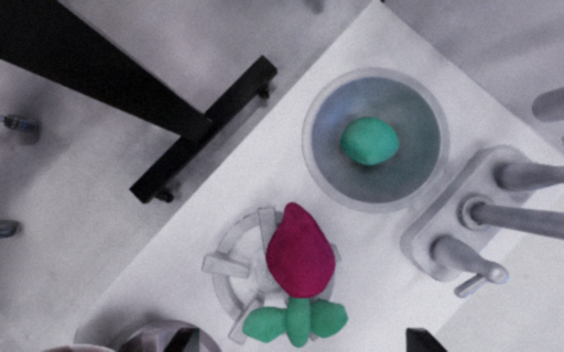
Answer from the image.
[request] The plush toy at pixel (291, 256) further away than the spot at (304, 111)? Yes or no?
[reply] no
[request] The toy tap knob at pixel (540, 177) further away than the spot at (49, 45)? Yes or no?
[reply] no
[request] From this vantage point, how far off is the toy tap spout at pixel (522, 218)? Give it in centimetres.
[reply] Roughly 14 cm from the viewpoint.
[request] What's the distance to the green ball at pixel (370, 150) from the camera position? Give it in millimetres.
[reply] 207 mm or so.
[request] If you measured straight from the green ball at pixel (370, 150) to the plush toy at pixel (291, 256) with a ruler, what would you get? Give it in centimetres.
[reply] Around 15 cm, point to point.
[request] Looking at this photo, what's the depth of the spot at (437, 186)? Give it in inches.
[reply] 8 in.
